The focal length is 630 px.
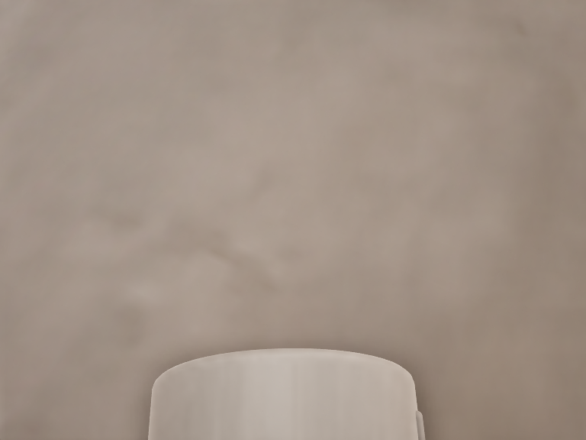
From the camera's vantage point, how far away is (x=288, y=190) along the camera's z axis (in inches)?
5.71

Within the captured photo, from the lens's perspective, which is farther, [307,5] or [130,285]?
[307,5]

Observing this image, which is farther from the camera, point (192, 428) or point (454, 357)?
point (454, 357)

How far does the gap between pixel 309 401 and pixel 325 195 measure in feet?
0.231

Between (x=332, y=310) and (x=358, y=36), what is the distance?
3.06 inches

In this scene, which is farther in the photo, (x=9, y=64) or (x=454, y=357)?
(x=9, y=64)

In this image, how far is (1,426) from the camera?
4.69 inches

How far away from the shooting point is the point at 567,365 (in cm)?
12.6

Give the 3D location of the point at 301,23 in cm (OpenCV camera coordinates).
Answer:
(0.2, -5.3, 17.0)

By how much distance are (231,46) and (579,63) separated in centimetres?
9.1

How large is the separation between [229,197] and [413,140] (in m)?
0.046

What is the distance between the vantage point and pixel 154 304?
13.1cm

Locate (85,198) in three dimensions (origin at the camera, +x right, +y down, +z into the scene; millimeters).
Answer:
(-47, -5, 143)

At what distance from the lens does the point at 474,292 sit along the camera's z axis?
0.438ft

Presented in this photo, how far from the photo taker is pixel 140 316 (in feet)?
0.426

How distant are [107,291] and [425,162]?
0.254 feet

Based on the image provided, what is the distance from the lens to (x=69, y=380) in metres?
0.123

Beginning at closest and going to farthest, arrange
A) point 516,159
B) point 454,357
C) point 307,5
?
1. point 454,357
2. point 516,159
3. point 307,5

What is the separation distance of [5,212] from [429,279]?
0.095 m

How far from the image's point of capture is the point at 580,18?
0.566ft

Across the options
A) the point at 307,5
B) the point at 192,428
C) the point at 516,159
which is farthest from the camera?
the point at 307,5

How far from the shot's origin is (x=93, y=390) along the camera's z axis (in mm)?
123

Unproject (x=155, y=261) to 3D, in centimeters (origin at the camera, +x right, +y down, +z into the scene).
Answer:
(-3.0, 0.9, 13.6)
